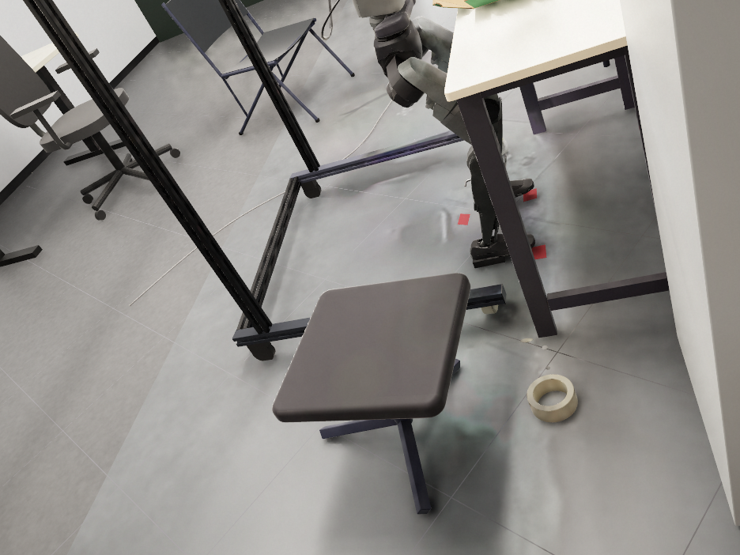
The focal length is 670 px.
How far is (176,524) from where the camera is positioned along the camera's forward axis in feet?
5.936

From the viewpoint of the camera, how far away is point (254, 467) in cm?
185.4

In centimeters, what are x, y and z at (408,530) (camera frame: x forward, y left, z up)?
(151.8, -8.7, -57.7)

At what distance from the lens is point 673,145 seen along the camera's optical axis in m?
0.859

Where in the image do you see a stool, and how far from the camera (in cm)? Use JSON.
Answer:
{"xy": [413, 345], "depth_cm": 143.1}

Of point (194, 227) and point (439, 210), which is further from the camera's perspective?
point (439, 210)

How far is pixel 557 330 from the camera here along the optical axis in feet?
5.893

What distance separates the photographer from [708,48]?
0.661 m

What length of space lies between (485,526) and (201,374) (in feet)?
3.897

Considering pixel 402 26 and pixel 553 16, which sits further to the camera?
pixel 402 26

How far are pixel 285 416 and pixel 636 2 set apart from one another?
1012 mm

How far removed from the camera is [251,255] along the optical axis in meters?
2.757

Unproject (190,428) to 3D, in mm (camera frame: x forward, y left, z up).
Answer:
(2088, 563, -474)

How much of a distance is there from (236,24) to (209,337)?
1.149 m

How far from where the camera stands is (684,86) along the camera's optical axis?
691 millimetres

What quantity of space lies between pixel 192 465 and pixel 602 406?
3.813 feet

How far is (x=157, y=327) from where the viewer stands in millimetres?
2624

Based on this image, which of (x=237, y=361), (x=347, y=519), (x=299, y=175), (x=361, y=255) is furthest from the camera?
(x=299, y=175)
